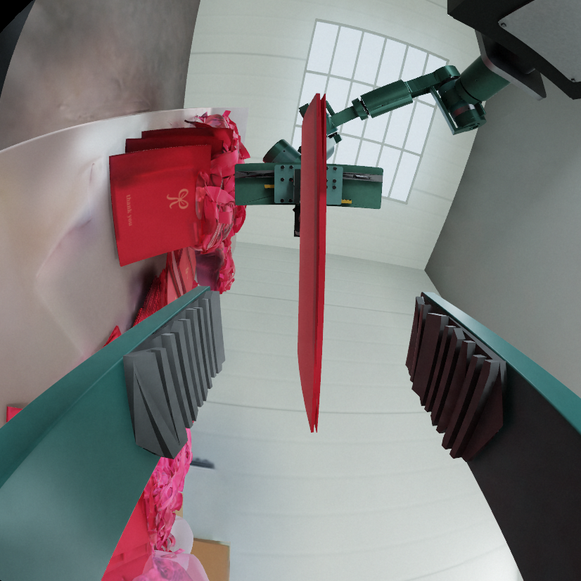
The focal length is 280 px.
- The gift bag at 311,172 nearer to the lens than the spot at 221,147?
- Yes.
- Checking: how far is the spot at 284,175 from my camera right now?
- 25.5 cm.
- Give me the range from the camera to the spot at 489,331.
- 4.9 cm.
